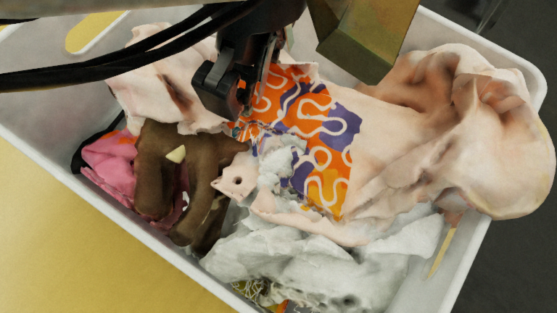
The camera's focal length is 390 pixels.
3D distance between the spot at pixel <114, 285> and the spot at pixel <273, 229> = 7.0 inches
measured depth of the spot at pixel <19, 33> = 12.3 inches
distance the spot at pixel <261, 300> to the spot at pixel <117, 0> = 11.2 inches
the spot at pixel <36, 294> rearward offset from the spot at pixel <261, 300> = 2.0 inches
